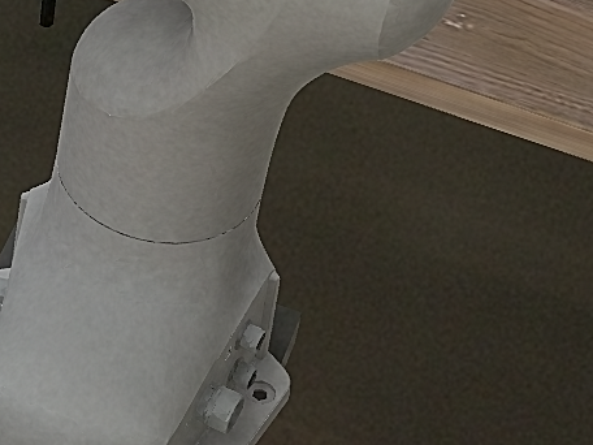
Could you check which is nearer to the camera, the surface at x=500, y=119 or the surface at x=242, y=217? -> the surface at x=242, y=217
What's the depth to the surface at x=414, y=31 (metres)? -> 1.60 metres
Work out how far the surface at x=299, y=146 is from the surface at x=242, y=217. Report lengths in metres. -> 1.53 metres
